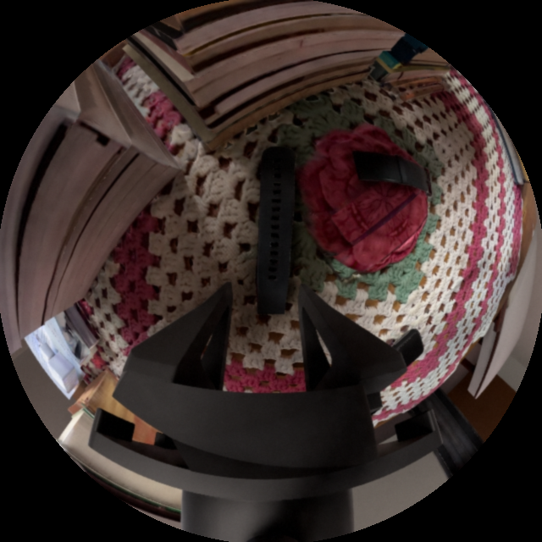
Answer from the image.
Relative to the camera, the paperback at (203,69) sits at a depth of 3.4cm.
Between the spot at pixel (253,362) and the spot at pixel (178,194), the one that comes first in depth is the spot at pixel (178,194).
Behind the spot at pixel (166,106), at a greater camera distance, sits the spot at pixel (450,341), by 6.8cm.
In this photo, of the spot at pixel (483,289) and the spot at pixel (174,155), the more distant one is the spot at pixel (483,289).
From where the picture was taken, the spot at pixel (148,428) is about 14.7cm away.
